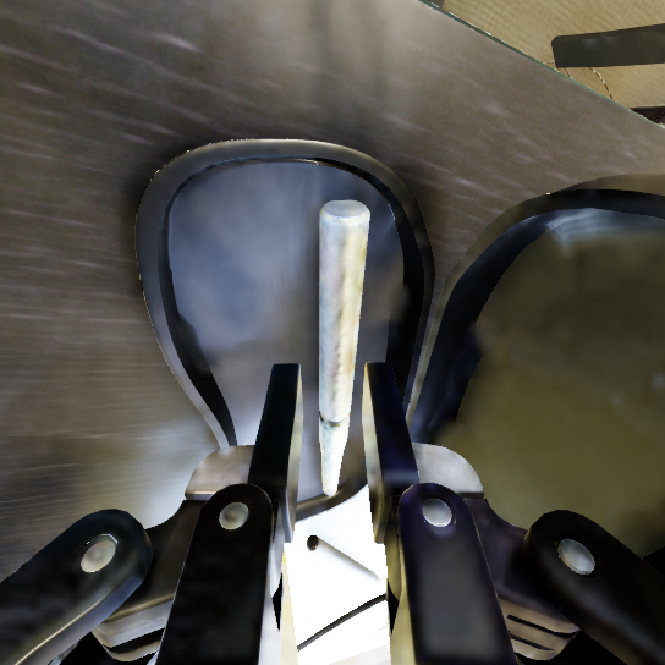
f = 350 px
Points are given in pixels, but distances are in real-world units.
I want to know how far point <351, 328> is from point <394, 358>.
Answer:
3.7 cm.
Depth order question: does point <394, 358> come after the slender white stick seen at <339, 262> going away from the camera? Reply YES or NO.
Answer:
YES.
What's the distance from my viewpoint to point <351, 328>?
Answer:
9.4 cm.
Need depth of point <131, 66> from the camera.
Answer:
6.5 cm.
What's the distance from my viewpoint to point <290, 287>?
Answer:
9.9 cm.
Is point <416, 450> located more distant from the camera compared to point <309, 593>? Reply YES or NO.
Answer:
NO.
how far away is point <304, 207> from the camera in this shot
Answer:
7.9 cm.
